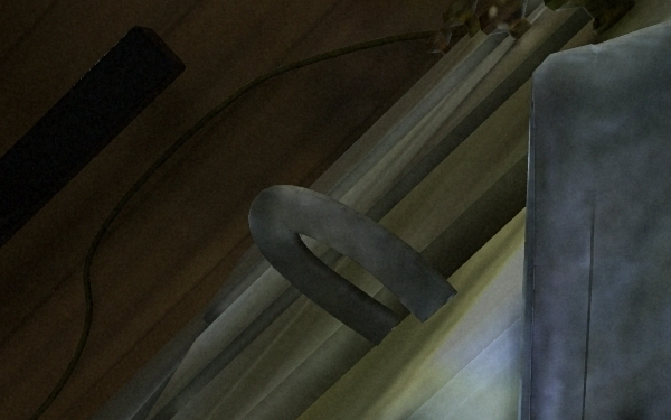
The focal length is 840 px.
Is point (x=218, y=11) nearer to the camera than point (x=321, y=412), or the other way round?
point (x=321, y=412)
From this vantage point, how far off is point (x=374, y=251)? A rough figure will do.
6 inches
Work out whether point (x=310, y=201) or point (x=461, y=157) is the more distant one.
point (x=461, y=157)
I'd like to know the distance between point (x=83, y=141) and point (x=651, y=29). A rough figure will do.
35 inches
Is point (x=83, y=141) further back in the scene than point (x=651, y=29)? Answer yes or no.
yes
